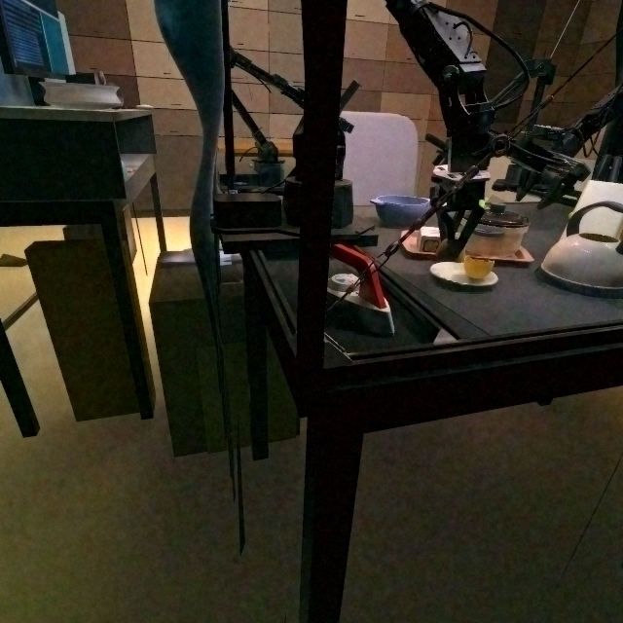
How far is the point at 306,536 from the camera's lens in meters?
0.51

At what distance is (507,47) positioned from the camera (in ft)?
1.54

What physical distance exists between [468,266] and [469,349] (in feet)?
0.80

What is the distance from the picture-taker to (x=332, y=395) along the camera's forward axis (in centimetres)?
35.3

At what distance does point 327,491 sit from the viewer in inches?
17.10

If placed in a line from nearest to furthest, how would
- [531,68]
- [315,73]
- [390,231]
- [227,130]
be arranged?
[315,73] → [390,231] → [227,130] → [531,68]

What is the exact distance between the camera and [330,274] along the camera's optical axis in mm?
612

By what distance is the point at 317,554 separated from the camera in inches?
19.05

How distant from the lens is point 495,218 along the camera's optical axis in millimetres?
678

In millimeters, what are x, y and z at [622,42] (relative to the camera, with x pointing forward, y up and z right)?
(1254, 868, 1002)

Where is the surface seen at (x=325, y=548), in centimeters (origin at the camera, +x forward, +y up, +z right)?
(48.3, -29.4, 1.8)

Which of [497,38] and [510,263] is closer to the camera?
[497,38]

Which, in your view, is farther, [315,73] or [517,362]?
[517,362]

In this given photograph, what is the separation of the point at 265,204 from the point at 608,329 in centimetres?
51.2

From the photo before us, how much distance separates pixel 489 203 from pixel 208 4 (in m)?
0.90

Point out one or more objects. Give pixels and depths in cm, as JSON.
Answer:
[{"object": "white kettle", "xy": [571, 270], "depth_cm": 57.6}, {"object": "blue-grey container", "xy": [413, 206], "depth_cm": 84.5}, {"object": "dark toy pot lid", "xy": [495, 220], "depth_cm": 67.2}]

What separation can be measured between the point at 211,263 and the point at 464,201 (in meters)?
0.54

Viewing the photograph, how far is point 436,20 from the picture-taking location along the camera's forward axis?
47.9 cm
